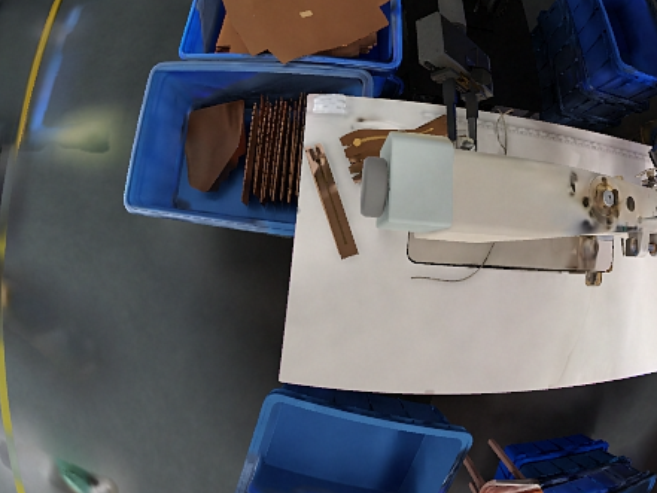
Query: Range to the brown zipper at [334, 198]?
Result: It's about 61.9 centimeters away.
Query: Which is nearer to us in this shot, the blue bin at [599, 5] or the white sewing machine at [541, 215]?
Result: The white sewing machine, it seems.
Query: Give me the range from the camera to the brown panel at [300, 15].
Result: Close to 71.0 centimeters.
Query: Point [240, 353]: less than 63 centimeters from camera? (yes/no)
Result: No
Query: From where this photo was taken, how far away is point [475, 11]?
Result: Its depth is about 100.8 centimeters.
Query: Checking: how far is point [58, 105] from my camera right now?
Result: Around 142.4 centimeters.
Query: Estimate depth: point [127, 289].
Result: Point [127, 289] sits about 140.3 centimeters away.
Query: From this vantage point, how far off is point [276, 246]?
Result: 139.5 centimeters.
